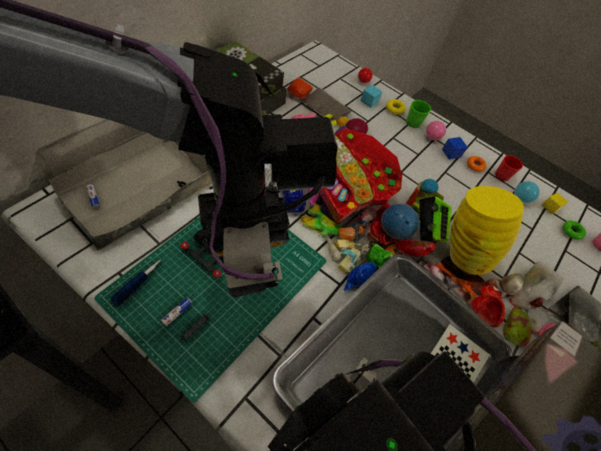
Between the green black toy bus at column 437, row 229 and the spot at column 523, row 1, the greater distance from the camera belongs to the spot at column 523, row 1.
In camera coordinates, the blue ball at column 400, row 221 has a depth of 65 cm.
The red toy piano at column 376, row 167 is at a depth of 70 cm.
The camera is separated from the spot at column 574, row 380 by 43 cm.
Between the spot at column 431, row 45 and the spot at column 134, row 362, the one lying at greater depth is the spot at column 431, row 45.
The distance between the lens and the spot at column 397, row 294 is 64 cm.
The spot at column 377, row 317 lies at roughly 61 cm from the camera.
